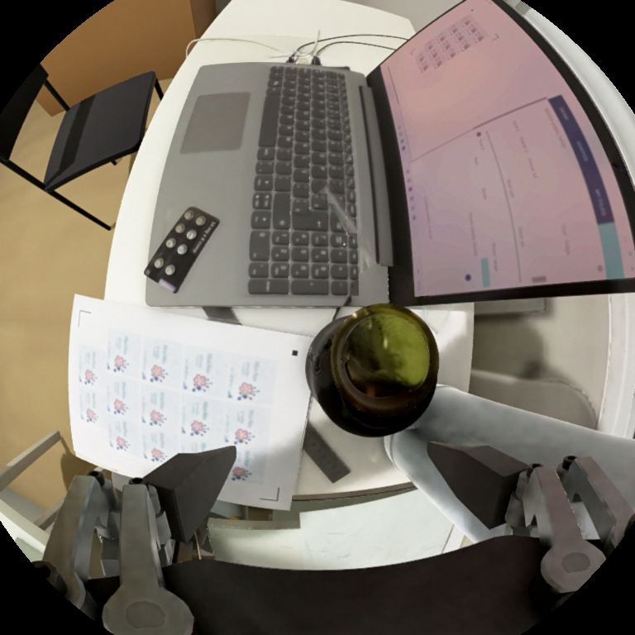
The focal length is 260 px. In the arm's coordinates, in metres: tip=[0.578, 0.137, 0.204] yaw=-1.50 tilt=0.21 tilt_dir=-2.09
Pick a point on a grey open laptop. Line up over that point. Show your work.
Grey open laptop: at (475, 145)
Spot straight below the gripper: (301, 385)
Gap right in the picture ≈ 0.130 m
Gap up in the picture ≈ 0.210 m
Picture right, in the arm's axes = (cos(yaw), sin(yaw)) = (cos(-1.50), sin(-1.50)) = (0.071, -0.997)
Picture up, in the arm's axes = (-sin(yaw), cos(yaw)) = (0.997, 0.071)
Move = gap right × picture right + gap up × picture up = 0.130 × (0.071, -0.997) + 0.210 × (0.997, 0.071) = (0.219, -0.115) m
Goal = tip + move = (0.578, 0.137) + (0.219, -0.115) = (0.797, 0.022) m
Length of the move = √(0.219² + (-0.115)²) = 0.247 m
Lined up already (within 0.02 m)? 0.247 ≥ 0.02, so no
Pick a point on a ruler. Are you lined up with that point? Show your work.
Ruler: at (329, 465)
Spot straight below the gripper: (301, 385)
Gap right in the picture ≈ 0.031 m
Gap up in the picture ≈ -0.100 m
Picture right, in the arm's axes = (cos(yaw), sin(yaw)) = (cos(-1.50), sin(-1.50)) = (0.071, -0.997)
Picture up, in the arm's axes = (-sin(yaw), cos(yaw)) = (0.997, 0.071)
Move = gap right × picture right + gap up × picture up = 0.031 × (0.071, -0.997) + (-0.100) × (0.997, 0.071) = (-0.097, -0.038) m
Goal = tip + move = (0.578, 0.137) + (-0.097, -0.038) = (0.481, 0.099) m
Length of the move = √((-0.097)² + (-0.038)²) = 0.104 m
Lined up (within 0.02 m)? 0.104 ≥ 0.02, so no
